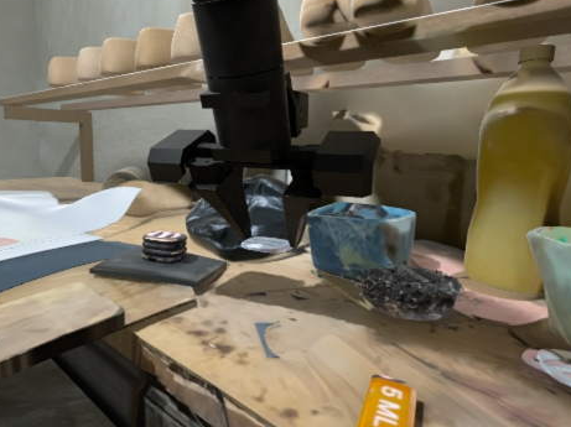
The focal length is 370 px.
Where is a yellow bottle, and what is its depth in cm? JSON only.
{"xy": [520, 150], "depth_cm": 36.6}
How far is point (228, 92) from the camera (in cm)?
25.0
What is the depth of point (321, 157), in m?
0.253
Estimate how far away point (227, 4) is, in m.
0.222
